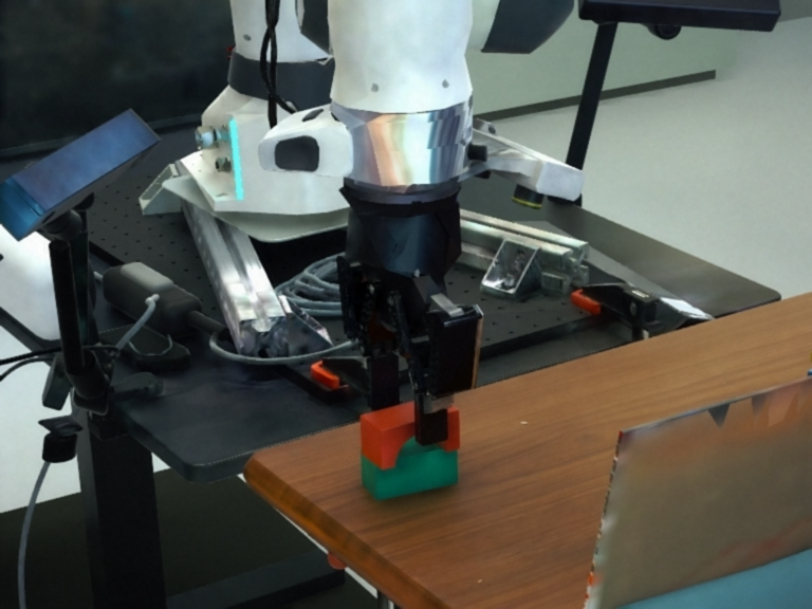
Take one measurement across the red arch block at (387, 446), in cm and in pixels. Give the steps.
Physical size ≈ 4.2 cm
Edges: (387, 408), (388, 468)
Size in the image = √((388 - 387)² + (468 - 408)²) = 60 px
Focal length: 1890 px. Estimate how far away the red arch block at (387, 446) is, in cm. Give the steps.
Depth = focal length · physical size / size in the image = 1890 · 4.2 / 60 = 132.3 cm
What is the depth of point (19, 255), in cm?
163.7
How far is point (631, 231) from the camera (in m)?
1.88
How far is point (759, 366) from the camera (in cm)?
144.8
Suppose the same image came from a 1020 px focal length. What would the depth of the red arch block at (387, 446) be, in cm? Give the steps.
Depth = focal length · physical size / size in the image = 1020 · 4.2 / 60 = 71.4 cm
